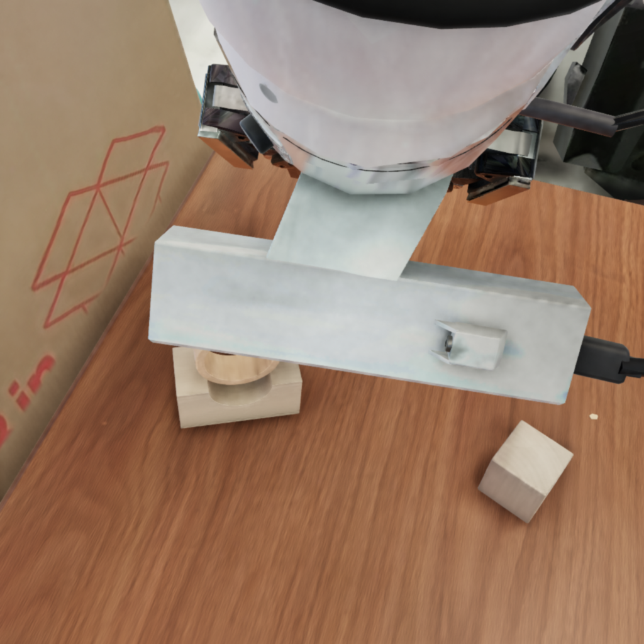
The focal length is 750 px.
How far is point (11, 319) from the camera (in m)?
0.363
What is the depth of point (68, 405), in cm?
37.9
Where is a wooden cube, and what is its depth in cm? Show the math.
Position in the image: (521, 470)
Endpoints: (500, 505), (546, 436)
Size in pixels = √((546 - 500)² + (505 - 436)²) = 83 px
Real size ≈ 4.0 cm
Depth = focal length · real size / size in pixels = 750 · 4.0 / 83 = 36.1 cm
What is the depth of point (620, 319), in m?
0.444
